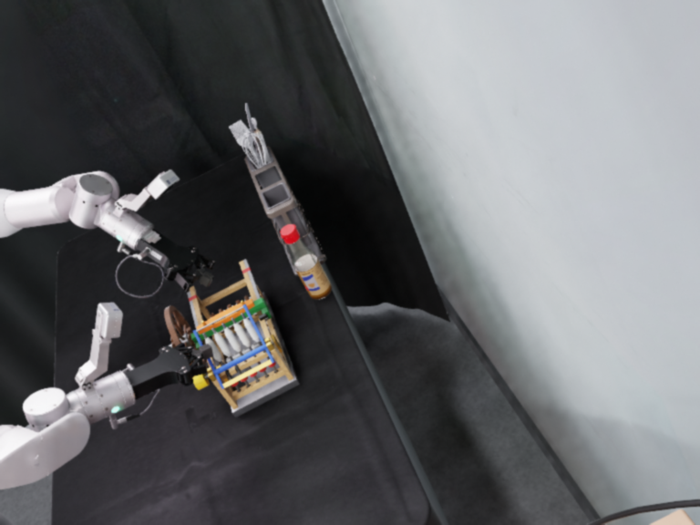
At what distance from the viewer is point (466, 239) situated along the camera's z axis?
5.004ft

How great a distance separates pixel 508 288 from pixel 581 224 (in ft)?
1.774

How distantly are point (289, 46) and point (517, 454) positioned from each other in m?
1.150

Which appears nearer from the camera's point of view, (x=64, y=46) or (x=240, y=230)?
(x=240, y=230)

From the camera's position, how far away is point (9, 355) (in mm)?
2358

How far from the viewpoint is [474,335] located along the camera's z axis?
6.885ft

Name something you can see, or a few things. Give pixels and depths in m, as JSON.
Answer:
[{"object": "sauce bottle", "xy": [312, 267], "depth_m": 1.382}, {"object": "grey utensil holder", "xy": [287, 205], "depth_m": 1.389}]

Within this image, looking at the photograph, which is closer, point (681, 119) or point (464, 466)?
point (681, 119)

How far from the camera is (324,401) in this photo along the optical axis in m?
1.252

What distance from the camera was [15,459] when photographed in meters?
0.992

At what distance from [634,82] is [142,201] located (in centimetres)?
91.8

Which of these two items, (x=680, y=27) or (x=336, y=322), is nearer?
(x=680, y=27)

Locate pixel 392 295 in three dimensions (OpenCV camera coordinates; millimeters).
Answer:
(132, 104, 2343)

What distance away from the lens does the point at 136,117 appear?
1.973 m

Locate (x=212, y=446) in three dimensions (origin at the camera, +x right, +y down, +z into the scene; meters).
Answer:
(-0.232, 0.310, 1.268)

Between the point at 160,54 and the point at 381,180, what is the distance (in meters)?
0.633

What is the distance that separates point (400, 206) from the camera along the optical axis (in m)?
1.953

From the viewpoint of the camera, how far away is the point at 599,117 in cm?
66.9
